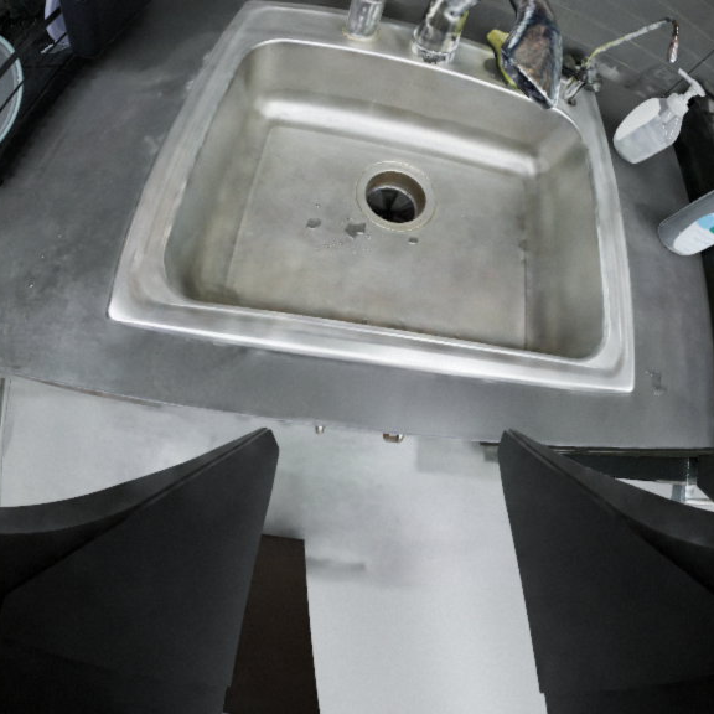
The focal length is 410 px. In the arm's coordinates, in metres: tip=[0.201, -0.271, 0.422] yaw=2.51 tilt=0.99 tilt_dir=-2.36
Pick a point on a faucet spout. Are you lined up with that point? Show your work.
Faucet spout: at (522, 53)
Where the gripper would land, going straight down: (318, 434)
Gap right in the image ≈ 0.098 m
Gap up in the image ≈ 0.246 m
Image right, in the arm's axes = (cos(yaw), sin(yaw)) = (cos(2.51), sin(2.51)) = (-0.807, 0.590)
Image up, in the arm's axes = (-sin(yaw), cos(yaw)) = (-0.590, -0.807)
Move = gap right · image right + gap up · image up = 0.098 · (-0.807, 0.590) + 0.246 · (-0.590, -0.807) = (-0.224, -0.141) m
Goal = tip + move = (0.201, -0.271) + (-0.224, -0.141) = (-0.023, -0.412) m
Length of the move = √((-0.224)² + (-0.141)²) = 0.265 m
Lined up (within 0.02 m)? 0.265 ≥ 0.02, so no
